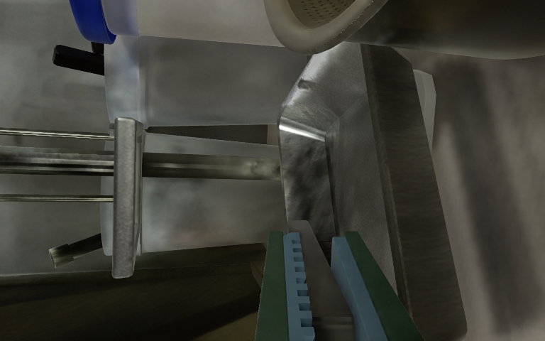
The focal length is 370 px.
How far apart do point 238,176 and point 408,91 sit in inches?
8.23

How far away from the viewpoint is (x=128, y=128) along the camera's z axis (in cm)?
24.5

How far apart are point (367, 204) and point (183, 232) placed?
250 millimetres

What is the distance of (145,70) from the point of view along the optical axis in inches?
16.19

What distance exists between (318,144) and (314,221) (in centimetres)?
8.2

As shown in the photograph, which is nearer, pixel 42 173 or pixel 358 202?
pixel 358 202

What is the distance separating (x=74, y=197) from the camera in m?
0.361

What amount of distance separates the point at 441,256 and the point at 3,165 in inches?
14.50

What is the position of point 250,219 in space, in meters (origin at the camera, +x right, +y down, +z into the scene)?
(-0.029, 0.065, 0.489)

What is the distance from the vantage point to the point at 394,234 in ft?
0.655

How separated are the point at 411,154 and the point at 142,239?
345 millimetres

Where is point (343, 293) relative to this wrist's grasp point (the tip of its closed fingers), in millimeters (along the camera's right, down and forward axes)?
(5, -1, -18)

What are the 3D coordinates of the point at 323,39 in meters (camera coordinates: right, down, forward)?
(0.019, -0.049, 0.139)

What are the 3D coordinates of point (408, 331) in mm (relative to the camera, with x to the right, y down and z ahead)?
(21, 25, 58)

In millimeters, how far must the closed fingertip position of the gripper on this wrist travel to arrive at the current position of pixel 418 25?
101

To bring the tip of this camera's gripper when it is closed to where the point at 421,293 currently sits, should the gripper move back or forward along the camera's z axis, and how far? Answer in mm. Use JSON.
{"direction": "forward", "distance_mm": 108}

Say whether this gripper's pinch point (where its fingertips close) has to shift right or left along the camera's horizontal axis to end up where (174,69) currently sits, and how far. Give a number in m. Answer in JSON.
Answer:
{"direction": "left", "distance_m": 0.122}

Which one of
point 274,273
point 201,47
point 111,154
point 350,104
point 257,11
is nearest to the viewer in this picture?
point 274,273

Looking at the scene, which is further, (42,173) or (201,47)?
(201,47)

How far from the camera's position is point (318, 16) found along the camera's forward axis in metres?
0.196

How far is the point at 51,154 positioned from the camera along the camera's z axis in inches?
13.76

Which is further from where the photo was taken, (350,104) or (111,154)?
(111,154)

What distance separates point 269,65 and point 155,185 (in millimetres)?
201

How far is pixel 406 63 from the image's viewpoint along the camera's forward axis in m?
0.263

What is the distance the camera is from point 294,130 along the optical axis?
401 millimetres

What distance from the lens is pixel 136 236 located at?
12.20 inches

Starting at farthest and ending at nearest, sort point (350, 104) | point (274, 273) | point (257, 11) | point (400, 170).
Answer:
1. point (350, 104)
2. point (257, 11)
3. point (400, 170)
4. point (274, 273)
